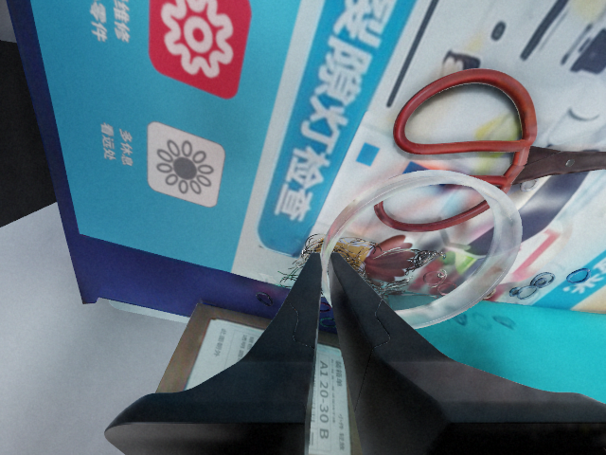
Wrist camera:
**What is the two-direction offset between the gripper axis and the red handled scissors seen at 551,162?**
In the end effector's frame, pointing the fingers straight at the red handled scissors seen at 551,162 calls for a shift of 14.6 cm to the right and 3.0 cm up.

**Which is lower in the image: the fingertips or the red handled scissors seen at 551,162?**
The fingertips are lower in the image.

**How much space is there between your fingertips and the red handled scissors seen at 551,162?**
The red handled scissors seen at 551,162 are 16.0 cm away.

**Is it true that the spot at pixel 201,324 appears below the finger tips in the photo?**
Yes.

